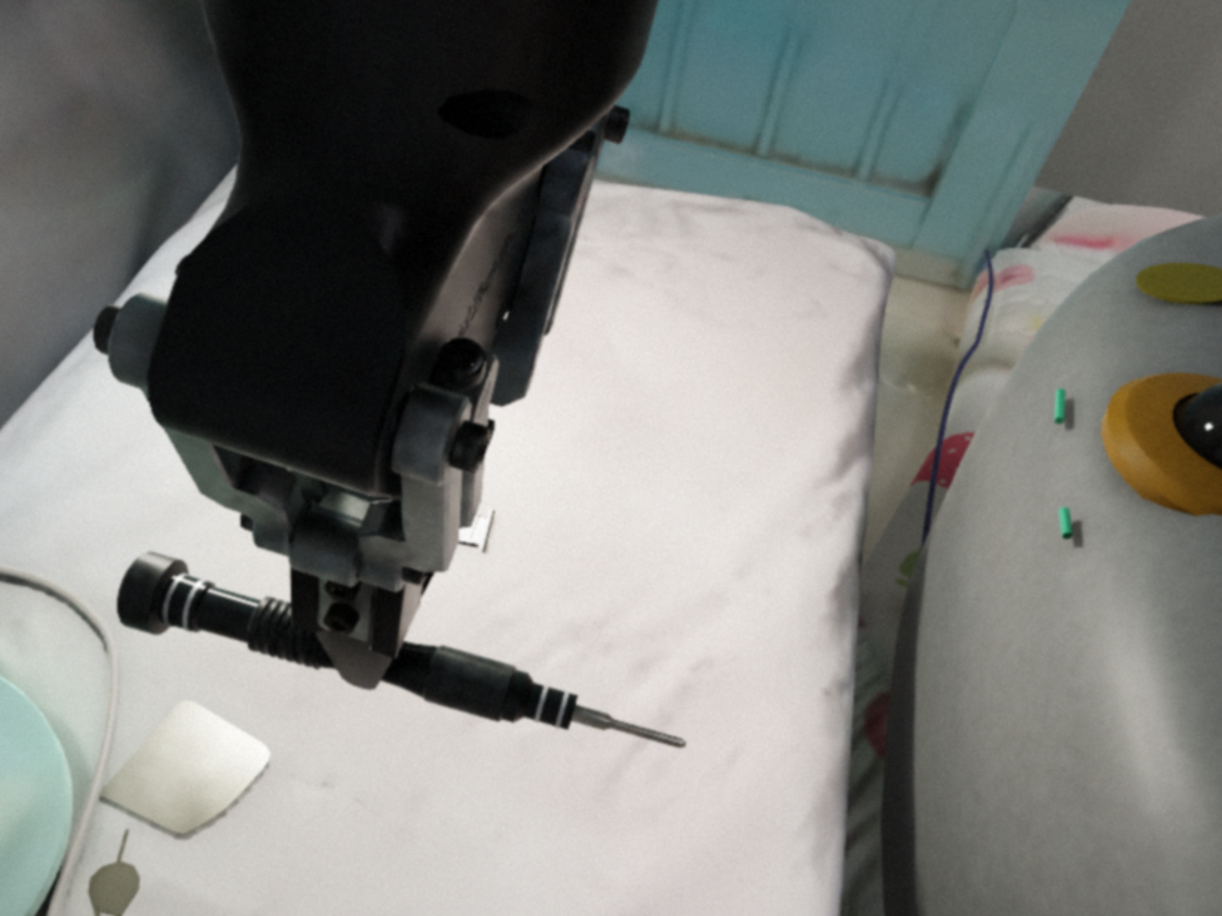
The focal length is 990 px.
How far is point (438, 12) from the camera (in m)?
0.088
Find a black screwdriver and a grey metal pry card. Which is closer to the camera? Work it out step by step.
Black screwdriver: at (254, 622), depth ~ 20.9 cm
Grey metal pry card: at (162, 772), depth ~ 32.3 cm
Comparison: 20.9 < 32.3
Closer: black screwdriver
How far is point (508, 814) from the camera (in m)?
0.329
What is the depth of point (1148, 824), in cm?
26.3
